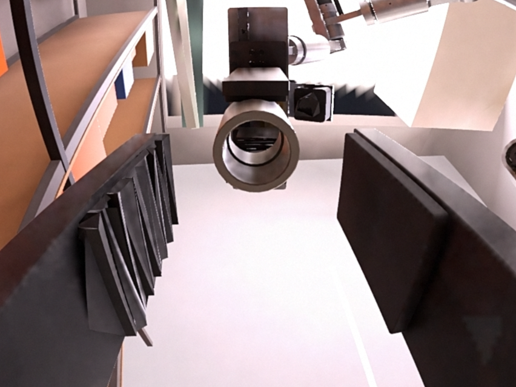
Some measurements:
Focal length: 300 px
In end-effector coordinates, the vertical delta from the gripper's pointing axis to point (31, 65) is 4.2 cm up.
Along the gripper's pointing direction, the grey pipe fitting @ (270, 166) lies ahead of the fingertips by 4.2 cm.
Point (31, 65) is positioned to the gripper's left.
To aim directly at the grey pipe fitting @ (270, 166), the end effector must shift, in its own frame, down.
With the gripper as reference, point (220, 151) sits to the left.
